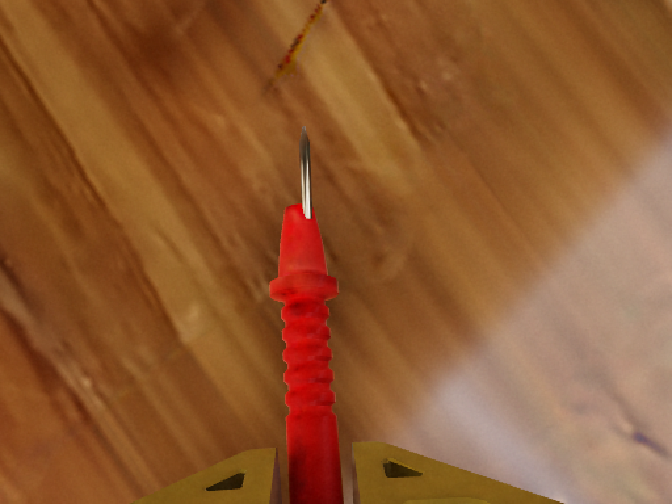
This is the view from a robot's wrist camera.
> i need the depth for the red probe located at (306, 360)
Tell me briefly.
It's about 9.3 centimetres away.
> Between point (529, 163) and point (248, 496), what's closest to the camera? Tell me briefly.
Point (248, 496), I think.
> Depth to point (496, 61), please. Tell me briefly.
Maybe 14.1 centimetres.
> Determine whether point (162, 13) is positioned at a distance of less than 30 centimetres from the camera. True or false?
True
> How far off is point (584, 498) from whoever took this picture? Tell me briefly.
Somewhere near 13.2 centimetres.
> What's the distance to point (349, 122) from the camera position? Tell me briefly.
I'd say 13.8 centimetres.
